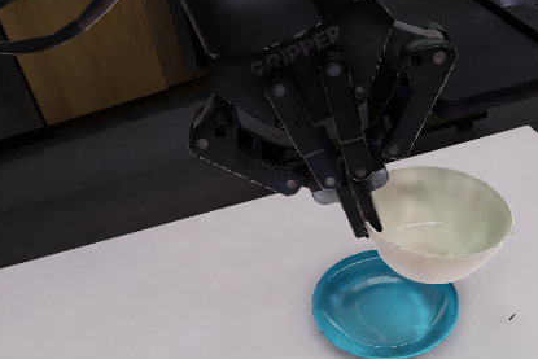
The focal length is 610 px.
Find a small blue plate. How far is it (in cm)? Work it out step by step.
Pixel: (353, 296)
Edge pixels: (317, 282), (446, 338)
Size in the image = √((446 - 317)² + (338 - 282)²) = 141 px
Actual size ≈ 9.9 cm
Depth = focal length · actual size / size in the image = 610 · 9.9 / 141 = 42.8 cm
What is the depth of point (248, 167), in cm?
29.0
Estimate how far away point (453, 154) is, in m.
0.550
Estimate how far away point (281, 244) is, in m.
0.492
